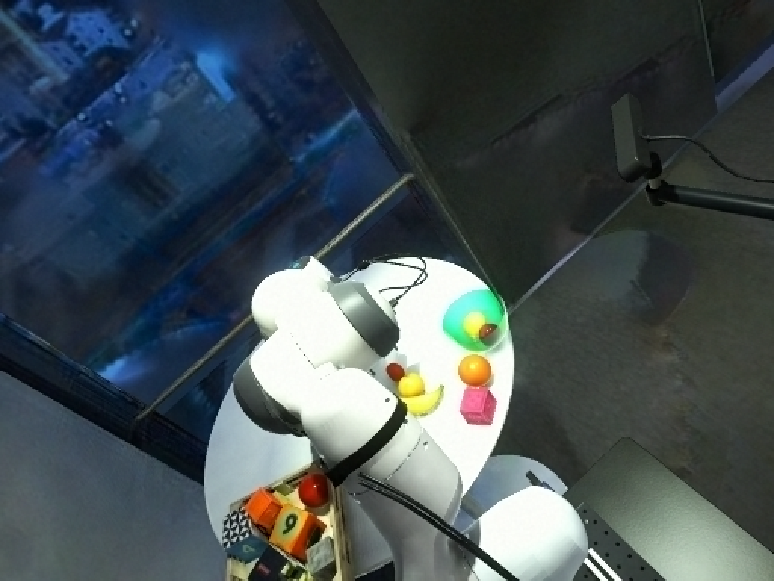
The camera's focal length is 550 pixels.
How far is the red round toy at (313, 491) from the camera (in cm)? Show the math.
Physical size ≈ 6.9 cm
Edge pixels: (313, 473), (313, 507)
Size in pixels = 507 − 473 = 34 px
Depth = focal length × physical size ÷ size in pixels = 550 × 6.9 ÷ 34 = 111.6 cm
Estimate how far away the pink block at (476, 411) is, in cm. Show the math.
Physical size ≈ 8.3 cm
Edge pixels: (473, 425), (482, 387)
Size in pixels = √((482 − 473)² + (425 − 387)²) = 39 px
Depth = focal length × physical size ÷ size in pixels = 550 × 8.3 ÷ 39 = 117.1 cm
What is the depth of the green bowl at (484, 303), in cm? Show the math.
Physical size ≈ 15.0 cm
Edge pixels: (443, 330), (506, 314)
Size in pixels = √((506 − 443)² + (330 − 314)²) = 65 px
Depth = focal length × physical size ÷ size in pixels = 550 × 15.0 ÷ 65 = 126.9 cm
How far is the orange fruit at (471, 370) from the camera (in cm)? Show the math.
Physical size ≈ 6.9 cm
Edge pixels: (458, 370), (491, 370)
Size in pixels = 491 − 458 = 33 px
Depth = focal length × physical size ÷ size in pixels = 550 × 6.9 ÷ 33 = 115.0 cm
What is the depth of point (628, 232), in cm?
266.4
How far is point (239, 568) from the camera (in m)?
1.20
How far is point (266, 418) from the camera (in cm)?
63.2
